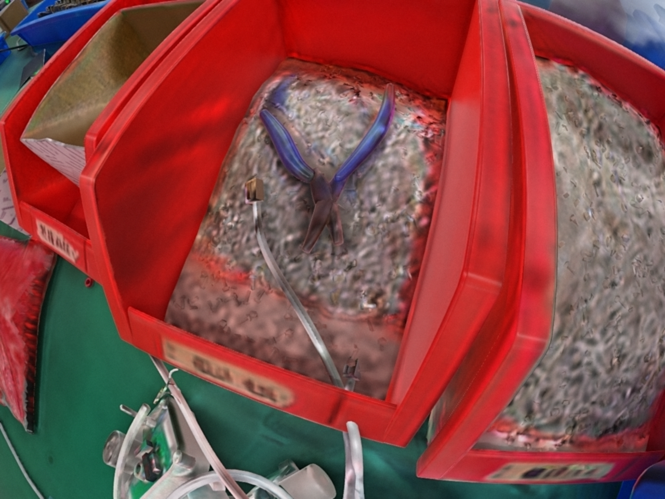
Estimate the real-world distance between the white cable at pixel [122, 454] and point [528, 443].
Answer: 20.5 centimetres.
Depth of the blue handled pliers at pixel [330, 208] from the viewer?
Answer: 16.5 centimetres.
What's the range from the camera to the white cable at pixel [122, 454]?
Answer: 13.0 centimetres.
